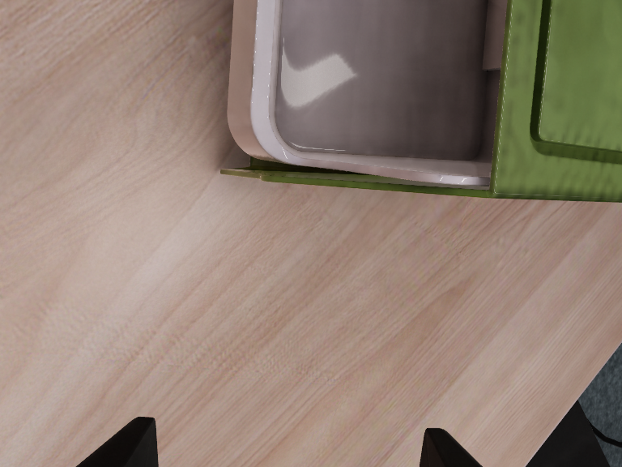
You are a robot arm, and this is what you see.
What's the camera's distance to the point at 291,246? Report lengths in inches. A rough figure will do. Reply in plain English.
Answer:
Along the camera's viewing axis, the point at 291,246 is 12 inches out.
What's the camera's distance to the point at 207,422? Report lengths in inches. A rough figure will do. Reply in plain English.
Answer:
Along the camera's viewing axis, the point at 207,422 is 11 inches out.
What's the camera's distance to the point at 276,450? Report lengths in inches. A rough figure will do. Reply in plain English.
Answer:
Along the camera's viewing axis, the point at 276,450 is 12 inches out.
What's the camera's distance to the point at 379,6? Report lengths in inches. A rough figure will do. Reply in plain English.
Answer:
Along the camera's viewing axis, the point at 379,6 is 11 inches out.
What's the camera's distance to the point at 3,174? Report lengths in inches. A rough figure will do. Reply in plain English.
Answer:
Along the camera's viewing axis, the point at 3,174 is 9 inches out.
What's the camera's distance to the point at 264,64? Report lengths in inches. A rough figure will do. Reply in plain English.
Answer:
Along the camera's viewing axis, the point at 264,64 is 8 inches out.
